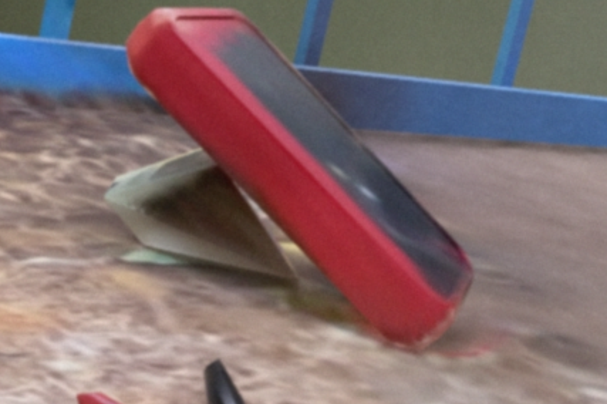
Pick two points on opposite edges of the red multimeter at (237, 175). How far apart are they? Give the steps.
Real size ≈ 17.4 cm
Edges: (126, 56), (392, 342)
Size in pixels = √((392 − 126)² + (342 − 56)²) = 391 px
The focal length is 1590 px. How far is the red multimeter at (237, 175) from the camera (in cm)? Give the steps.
Distance = focal length × real size / size in pixels = 1590 × 17.4 / 391 = 70.8 cm
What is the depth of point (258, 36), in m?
0.77
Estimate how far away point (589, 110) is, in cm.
136.9
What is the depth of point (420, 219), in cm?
76.5
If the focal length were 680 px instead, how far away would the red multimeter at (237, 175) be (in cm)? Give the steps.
Distance = focal length × real size / size in pixels = 680 × 17.4 / 391 = 30.3 cm
